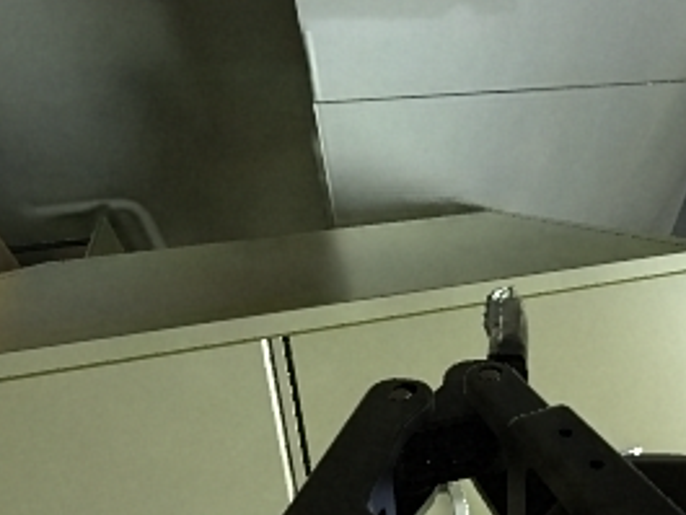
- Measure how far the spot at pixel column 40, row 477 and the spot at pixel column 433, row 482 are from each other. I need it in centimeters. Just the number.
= 34.1
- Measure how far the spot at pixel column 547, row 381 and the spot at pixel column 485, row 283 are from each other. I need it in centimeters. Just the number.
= 8.9
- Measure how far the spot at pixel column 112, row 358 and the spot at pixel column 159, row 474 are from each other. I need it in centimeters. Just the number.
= 7.8
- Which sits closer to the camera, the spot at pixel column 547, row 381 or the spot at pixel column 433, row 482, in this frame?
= spot at pixel column 433, row 482
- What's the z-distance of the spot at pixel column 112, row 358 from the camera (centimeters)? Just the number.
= 38.1
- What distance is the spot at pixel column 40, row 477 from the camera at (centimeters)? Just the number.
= 39.1
